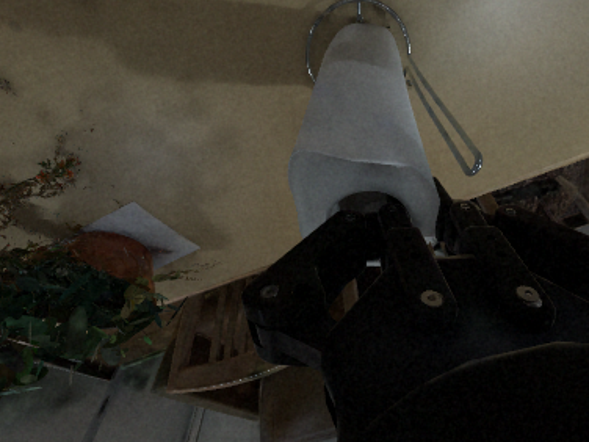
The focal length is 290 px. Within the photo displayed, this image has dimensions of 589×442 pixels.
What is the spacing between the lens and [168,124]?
18.22 inches

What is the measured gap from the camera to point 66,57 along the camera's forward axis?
0.414 metres

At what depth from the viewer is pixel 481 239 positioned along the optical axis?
0.284ft

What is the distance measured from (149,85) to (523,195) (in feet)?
5.589

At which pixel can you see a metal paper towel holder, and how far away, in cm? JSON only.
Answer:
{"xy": [362, 0], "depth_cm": 28.9}

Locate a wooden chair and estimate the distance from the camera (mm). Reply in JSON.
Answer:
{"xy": [205, 373], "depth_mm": 923}

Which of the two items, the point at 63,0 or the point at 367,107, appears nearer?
the point at 367,107

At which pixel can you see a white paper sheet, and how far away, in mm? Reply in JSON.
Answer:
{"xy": [146, 226], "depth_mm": 614}

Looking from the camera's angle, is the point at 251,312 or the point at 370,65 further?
the point at 370,65

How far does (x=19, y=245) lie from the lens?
674 mm

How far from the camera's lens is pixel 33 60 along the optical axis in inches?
16.65

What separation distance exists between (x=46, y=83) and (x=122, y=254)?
0.268 metres

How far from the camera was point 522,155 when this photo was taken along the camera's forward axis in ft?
1.385

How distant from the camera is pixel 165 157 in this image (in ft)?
1.654

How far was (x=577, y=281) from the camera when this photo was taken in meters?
0.090

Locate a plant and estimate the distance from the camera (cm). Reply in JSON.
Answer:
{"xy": [3, 311], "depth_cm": 41.6}

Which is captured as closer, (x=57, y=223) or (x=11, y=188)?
(x=11, y=188)

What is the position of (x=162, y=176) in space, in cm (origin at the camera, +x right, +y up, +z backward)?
(-19.1, 7.6, -53.1)

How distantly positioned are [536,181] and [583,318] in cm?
171.7

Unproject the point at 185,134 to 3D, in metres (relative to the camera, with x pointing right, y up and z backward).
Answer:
(-0.142, 0.130, -0.471)

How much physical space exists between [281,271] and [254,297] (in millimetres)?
11
